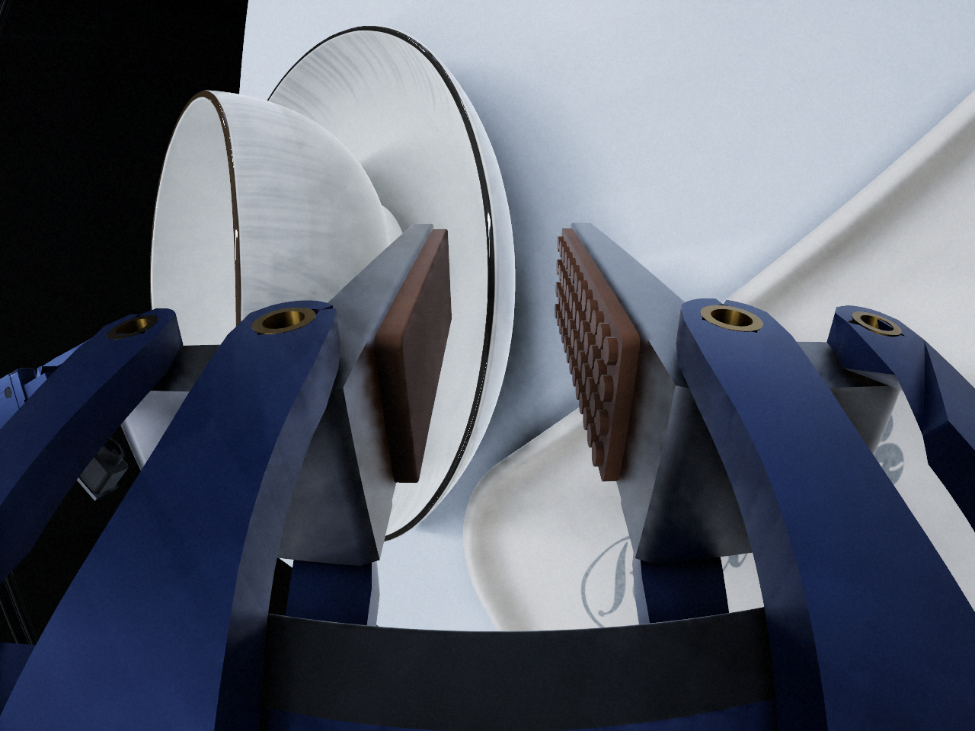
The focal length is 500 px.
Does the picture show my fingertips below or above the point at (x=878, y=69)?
In the picture, the fingertips are below the point at (x=878, y=69).
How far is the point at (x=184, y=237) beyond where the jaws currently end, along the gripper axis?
Roughly 7 cm ahead of the tips.
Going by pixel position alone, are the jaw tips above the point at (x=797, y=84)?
No.
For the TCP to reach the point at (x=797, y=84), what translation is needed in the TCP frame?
You'd move 7 cm to the right, 5 cm up and 1 cm forward.
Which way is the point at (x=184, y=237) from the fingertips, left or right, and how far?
Just about 12 cm to the left.
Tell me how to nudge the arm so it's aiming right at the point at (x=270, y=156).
Jog 5 cm to the left and 3 cm up.
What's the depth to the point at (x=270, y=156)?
Approximately 10 cm.
